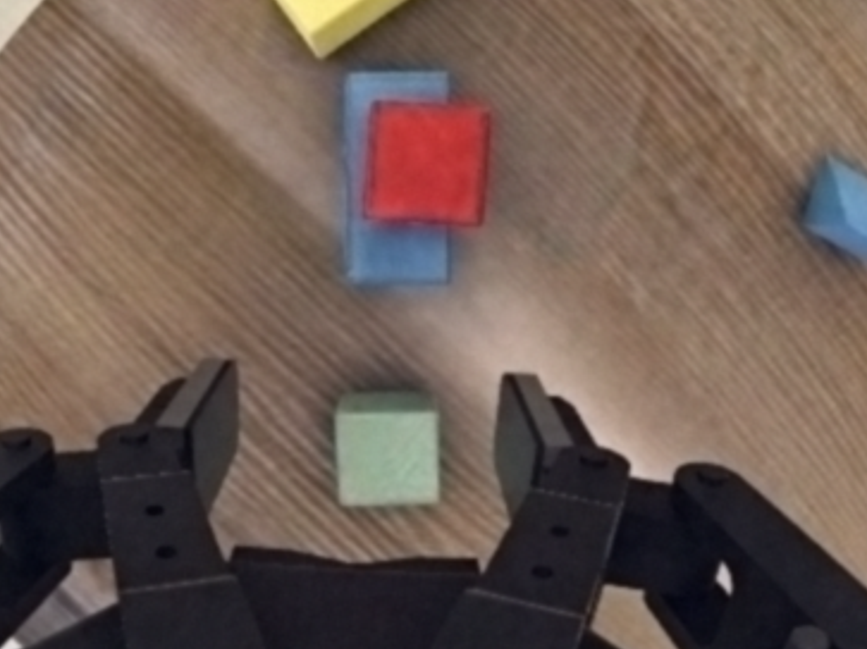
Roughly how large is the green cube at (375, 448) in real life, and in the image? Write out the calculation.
Actual span ≈ 3.0 cm
Edge pixels: (334, 448), (439, 448)
Span in pixels = 439 − 334 = 105 px
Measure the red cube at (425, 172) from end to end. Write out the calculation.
Actual span ≈ 2.9 cm
Edge pixels: (422, 224), (430, 102)
Span in pixels = √((430 − 422)² + (224 − 102)²) = 122 px
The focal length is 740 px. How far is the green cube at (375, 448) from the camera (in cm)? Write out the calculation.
Depth = focal length × actual span / span in pixels = 740 × 3.0 / 105 = 21.1 cm
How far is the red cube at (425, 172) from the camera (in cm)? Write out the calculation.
Depth = focal length × actual span / span in pixels = 740 × 2.9 / 122 = 17.6 cm
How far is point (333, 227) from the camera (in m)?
0.236
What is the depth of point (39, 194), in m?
0.239
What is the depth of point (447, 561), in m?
0.087
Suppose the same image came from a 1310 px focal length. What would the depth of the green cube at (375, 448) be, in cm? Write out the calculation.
Depth = focal length × actual span / span in pixels = 1310 × 3.0 / 105 = 37.4 cm
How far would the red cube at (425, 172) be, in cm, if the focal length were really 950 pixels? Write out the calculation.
Depth = focal length × actual span / span in pixels = 950 × 2.9 / 122 = 22.6 cm
